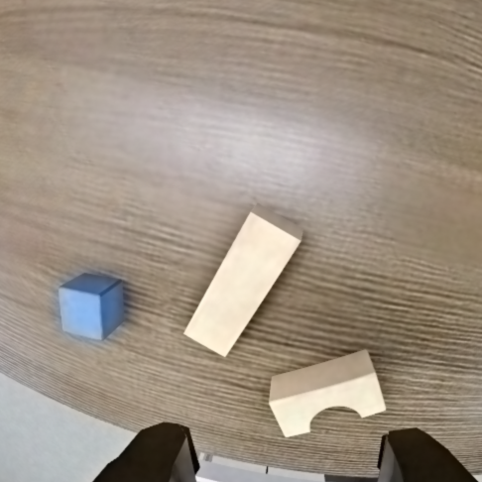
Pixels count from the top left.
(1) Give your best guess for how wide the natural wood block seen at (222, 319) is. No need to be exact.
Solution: About 3 centimeters.
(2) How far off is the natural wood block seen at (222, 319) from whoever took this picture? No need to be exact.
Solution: I'd estimate 20 centimeters.
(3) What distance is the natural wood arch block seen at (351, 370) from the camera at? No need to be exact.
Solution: The camera is 19 centimeters from the natural wood arch block seen at (351, 370).
